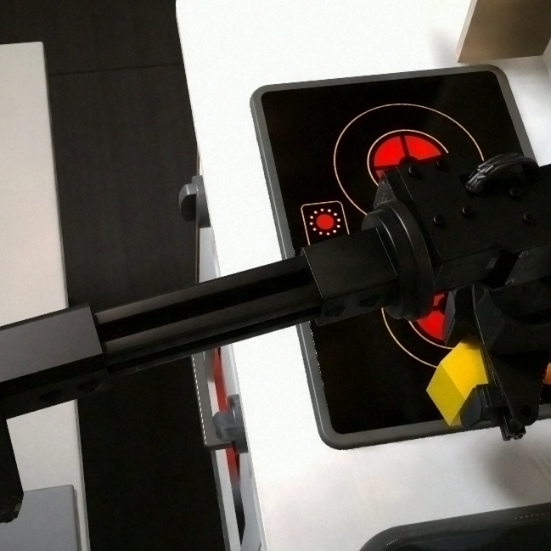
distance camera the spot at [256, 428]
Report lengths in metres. It's about 0.621 m away.
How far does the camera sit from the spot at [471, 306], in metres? 0.536 m.
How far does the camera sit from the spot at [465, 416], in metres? Maybe 0.542 m.
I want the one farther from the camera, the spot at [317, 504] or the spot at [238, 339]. The spot at [317, 504] is the more distant one.
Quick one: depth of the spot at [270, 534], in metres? Around 0.591 m.
